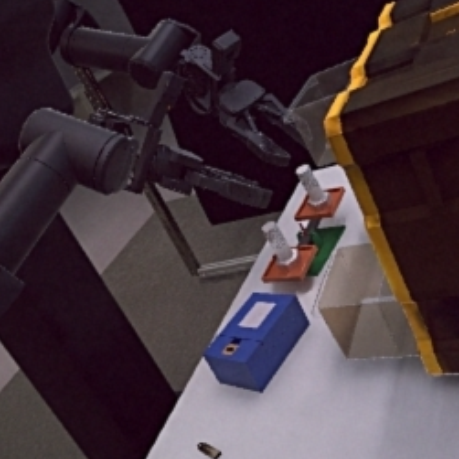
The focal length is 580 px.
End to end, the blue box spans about 15cm.
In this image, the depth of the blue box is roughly 75cm.
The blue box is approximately 9cm in width.
